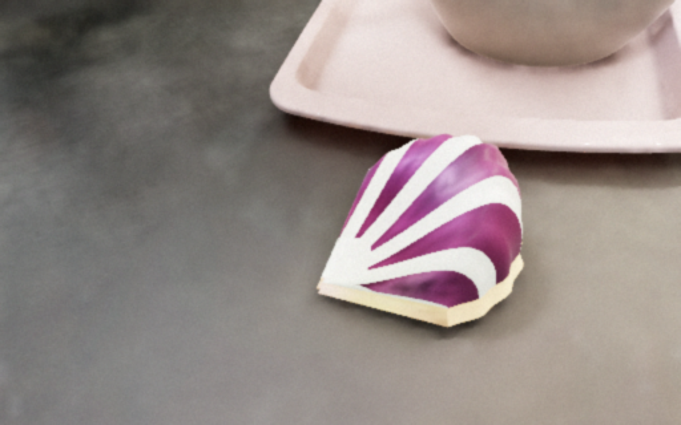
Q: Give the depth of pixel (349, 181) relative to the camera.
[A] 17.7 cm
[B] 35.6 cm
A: [A] 17.7 cm
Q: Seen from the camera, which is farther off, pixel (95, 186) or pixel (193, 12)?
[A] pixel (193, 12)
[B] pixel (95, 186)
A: [A] pixel (193, 12)
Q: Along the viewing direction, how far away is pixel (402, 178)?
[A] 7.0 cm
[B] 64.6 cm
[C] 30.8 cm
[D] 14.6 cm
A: [D] 14.6 cm
